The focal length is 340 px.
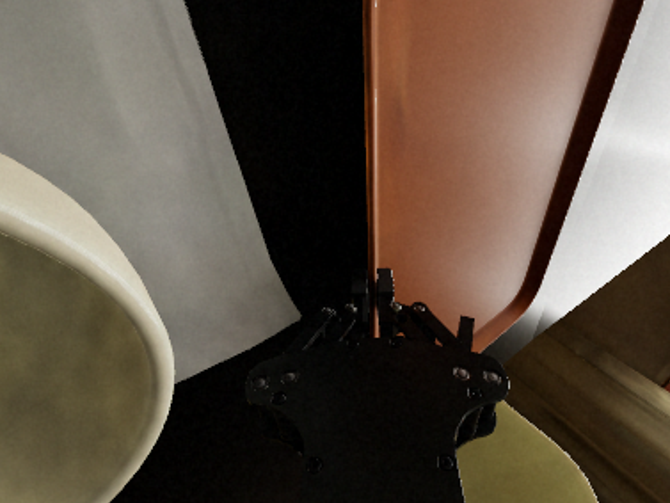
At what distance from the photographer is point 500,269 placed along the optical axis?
280 millimetres

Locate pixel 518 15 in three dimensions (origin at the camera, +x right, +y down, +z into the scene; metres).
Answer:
(0.090, -0.114, 0.154)

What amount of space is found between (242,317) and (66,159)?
9.2 centimetres

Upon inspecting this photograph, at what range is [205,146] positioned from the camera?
124 millimetres

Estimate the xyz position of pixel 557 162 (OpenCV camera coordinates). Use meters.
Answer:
(0.178, -0.070, 0.251)

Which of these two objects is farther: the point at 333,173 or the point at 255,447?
the point at 255,447

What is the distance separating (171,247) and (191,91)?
5.6cm

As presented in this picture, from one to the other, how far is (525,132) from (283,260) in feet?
0.559

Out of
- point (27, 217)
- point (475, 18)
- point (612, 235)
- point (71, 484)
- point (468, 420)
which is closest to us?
point (27, 217)

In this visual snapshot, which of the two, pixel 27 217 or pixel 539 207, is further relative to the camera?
pixel 539 207

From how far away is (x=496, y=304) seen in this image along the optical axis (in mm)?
313

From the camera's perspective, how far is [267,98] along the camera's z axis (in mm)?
129

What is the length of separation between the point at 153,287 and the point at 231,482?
0.544 ft

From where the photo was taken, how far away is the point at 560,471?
0.729 m

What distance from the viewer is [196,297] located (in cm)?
15.0

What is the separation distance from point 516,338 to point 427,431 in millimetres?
395

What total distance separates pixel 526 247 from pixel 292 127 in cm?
25.2

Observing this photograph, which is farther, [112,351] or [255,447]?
[255,447]

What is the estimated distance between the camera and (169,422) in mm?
179

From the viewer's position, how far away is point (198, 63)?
0.111m

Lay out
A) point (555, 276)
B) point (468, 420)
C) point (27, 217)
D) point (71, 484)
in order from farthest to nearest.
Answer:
point (555, 276)
point (468, 420)
point (71, 484)
point (27, 217)

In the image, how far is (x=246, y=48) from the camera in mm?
118

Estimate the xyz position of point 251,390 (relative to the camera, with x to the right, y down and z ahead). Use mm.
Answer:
(-26, 47, 119)
